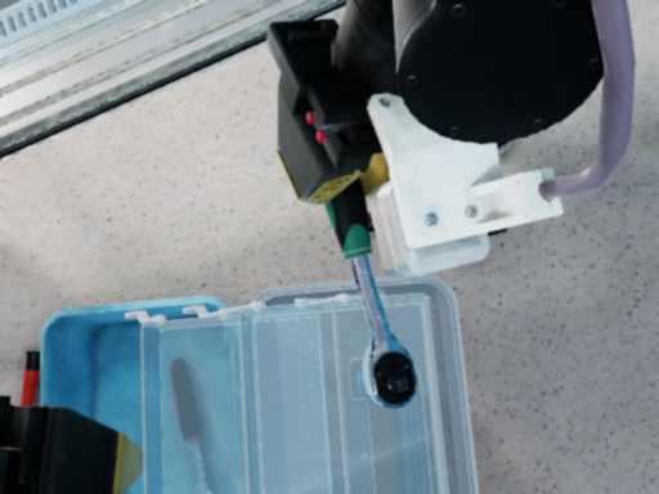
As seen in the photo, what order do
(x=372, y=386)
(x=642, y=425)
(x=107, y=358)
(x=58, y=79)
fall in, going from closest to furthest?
(x=372, y=386) < (x=642, y=425) < (x=107, y=358) < (x=58, y=79)

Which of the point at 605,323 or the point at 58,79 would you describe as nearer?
the point at 605,323

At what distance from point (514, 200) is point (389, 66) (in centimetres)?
7.5

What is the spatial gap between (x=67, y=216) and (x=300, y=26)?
381 mm

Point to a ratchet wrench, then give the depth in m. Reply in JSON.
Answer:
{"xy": [354, 242], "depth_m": 0.360}

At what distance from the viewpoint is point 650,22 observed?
553 millimetres

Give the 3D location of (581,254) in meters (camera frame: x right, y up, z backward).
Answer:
(0.208, -0.006, -0.528)

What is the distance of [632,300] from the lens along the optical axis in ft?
1.69

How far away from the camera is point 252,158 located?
579 mm

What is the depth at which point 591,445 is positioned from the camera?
502 millimetres

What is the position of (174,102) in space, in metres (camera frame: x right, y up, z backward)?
(-0.145, 0.136, -0.598)

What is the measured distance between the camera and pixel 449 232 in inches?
10.29

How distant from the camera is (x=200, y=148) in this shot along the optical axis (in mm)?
587

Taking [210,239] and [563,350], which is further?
[210,239]

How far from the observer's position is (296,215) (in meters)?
0.56

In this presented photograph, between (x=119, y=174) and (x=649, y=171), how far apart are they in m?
0.47

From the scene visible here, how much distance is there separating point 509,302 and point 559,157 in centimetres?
13.2

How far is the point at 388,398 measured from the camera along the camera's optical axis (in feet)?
1.16
